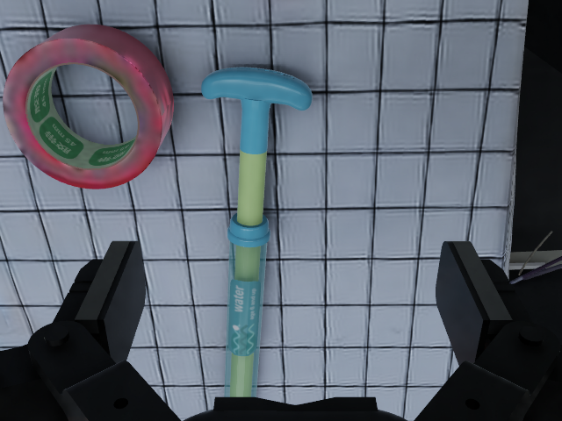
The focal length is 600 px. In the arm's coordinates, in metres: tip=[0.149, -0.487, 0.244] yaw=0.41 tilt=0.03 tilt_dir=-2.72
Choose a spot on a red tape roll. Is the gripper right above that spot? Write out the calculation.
Red tape roll: pixel (65, 161)
Spot straight below the gripper: (295, 40)
Offset right in the image: about -0.162 m
Offset up in the image: about -0.077 m
Image right, in the arm's axes = (cos(yaw), sin(yaw)) = (cos(0.41), sin(0.41)) = (0.917, 0.399)
Image up, in the arm's axes = (-sin(yaw), cos(yaw)) = (-0.399, 0.917)
Move = offset right * image right + offset up * image up = -0.162 * (0.917, 0.399) + (-0.077) * (-0.399, 0.917) = (-0.118, -0.135) m
Goal = tip + move = (0.149, -0.487) + (-0.118, -0.135) = (0.031, -0.622) m
Distance to move = sqrt((-0.118)^2 + (-0.135)^2) = 0.179 m
Lined up (within 0.02 m)? 0.179 >= 0.02, so no
